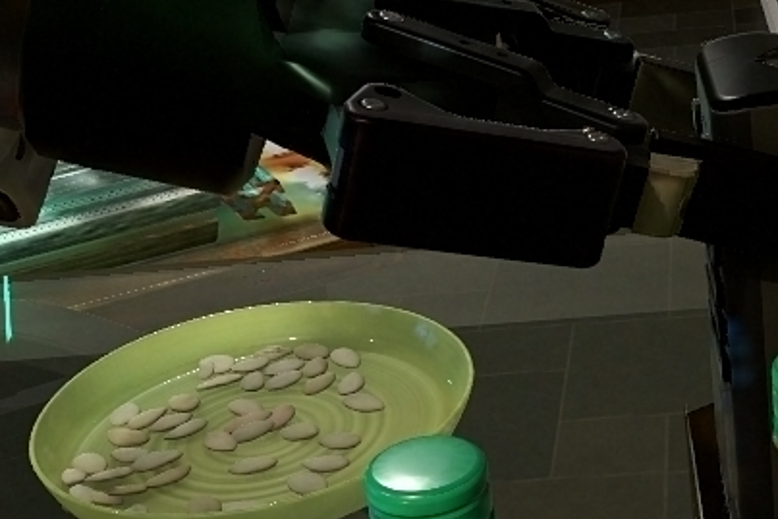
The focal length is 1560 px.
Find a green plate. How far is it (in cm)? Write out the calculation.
Pixel: (390, 367)
Edges: (35, 472), (472, 375)
Apparent size = √((472 − 35)² + (472 − 375)²) = 448 px
Real size ≈ 18.5 cm
Depth = focal length × real size / apparent size = 1560 × 18.5 / 448 = 64.4 cm
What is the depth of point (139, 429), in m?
0.68
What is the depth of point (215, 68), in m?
0.33
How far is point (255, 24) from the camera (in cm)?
32.7
